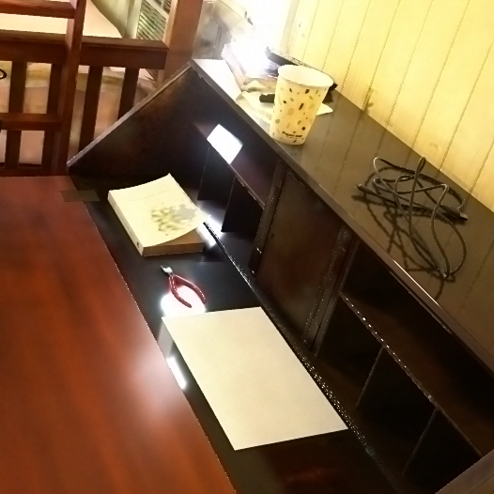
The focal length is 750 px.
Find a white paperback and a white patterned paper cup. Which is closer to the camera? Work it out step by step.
White paperback: at (150, 219), depth ~ 140.8 cm
White patterned paper cup: at (301, 99), depth ~ 119.6 cm
Comparison: 119.6 < 140.8
Closer to the camera: white patterned paper cup
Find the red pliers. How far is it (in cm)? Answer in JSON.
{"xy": [173, 287], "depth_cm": 126.8}
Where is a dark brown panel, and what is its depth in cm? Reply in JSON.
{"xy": [300, 271], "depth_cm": 121.6}
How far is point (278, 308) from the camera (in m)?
1.279
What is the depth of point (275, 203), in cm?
126.9
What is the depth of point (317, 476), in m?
0.990
